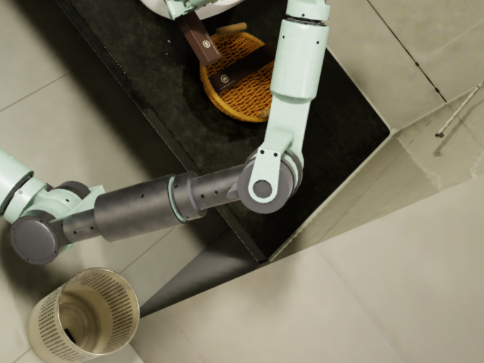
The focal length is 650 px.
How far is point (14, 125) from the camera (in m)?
1.929
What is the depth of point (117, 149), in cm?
206.0
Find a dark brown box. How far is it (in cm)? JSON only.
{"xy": [201, 39], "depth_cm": 108.9}
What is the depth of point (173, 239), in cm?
203.7
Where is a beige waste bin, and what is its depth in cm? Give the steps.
Location: (99, 328)
Endpoints: (58, 287), (109, 354)
Apparent span = sqrt((109 - 58)^2 + (354 - 287)^2) = 84 px
Real span: about 21.3 cm
Distance = focal length * real span / apparent span = 650 * 21.3 / 84 = 164.8 cm
